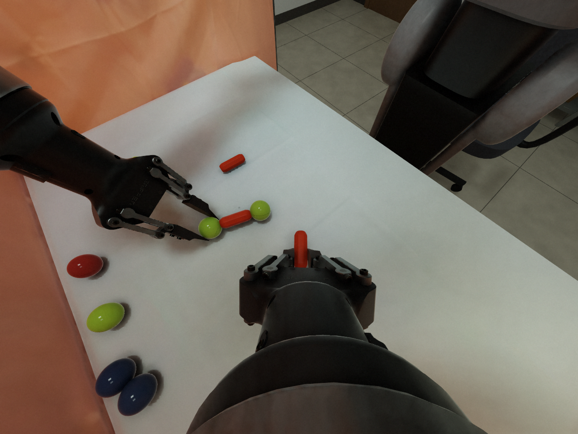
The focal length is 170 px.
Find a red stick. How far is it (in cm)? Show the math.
Pixel: (236, 218)
Edge pixels: (219, 224), (250, 213)
Size in the image = √((250 - 219)² + (224 - 213)²) = 33 px
Physical size ≈ 5.1 cm
Distance from the camera = focal length × physical size / size in the image = 170 × 5.1 / 33 = 26.3 cm
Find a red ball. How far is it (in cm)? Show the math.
Pixel: (75, 267)
Edge pixels: (82, 254), (87, 277)
Size in the image = √((87 - 82)² + (277 - 254)²) = 24 px
Physical size ≈ 3.4 cm
Distance from the camera = focal length × physical size / size in the image = 170 × 3.4 / 24 = 24.1 cm
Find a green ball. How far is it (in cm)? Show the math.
Pixel: (98, 321)
Edge pixels: (99, 306), (111, 329)
Size in the image = √((111 - 99)² + (329 - 306)²) = 26 px
Physical size ≈ 3.3 cm
Distance from the camera = focal length × physical size / size in the image = 170 × 3.3 / 26 = 21.6 cm
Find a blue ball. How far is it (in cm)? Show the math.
Pixel: (135, 394)
Edge pixels: (126, 384), (148, 405)
Size in the image = √((148 - 126)² + (405 - 384)²) = 30 px
Physical size ≈ 3.4 cm
Distance from the camera = focal length × physical size / size in the image = 170 × 3.4 / 30 = 19.3 cm
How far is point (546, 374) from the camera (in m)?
0.216
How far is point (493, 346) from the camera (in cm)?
22.7
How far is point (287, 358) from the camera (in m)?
0.035
